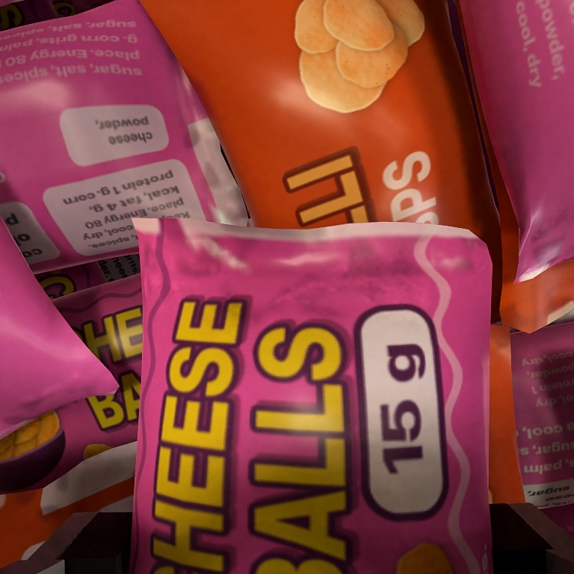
Q: How far is it from the surface at column 233, row 181 over to the surface at column 169, row 316?
A: It comes to 60mm.
Q: what depth is the surface at column 258, row 315 at
A: I'd estimate 71mm.
Q: How far is the surface at column 368, row 214 away from the surface at column 258, row 315?
A: ~58mm
Q: Need the farther of the surface at column 169, row 316 and the surface at column 368, row 214 from the camera.
A: Probably the surface at column 368, row 214.
Q: Straight-line distance, the surface at column 18, row 308 to the surface at column 239, row 423?
A: Estimated: 63mm.
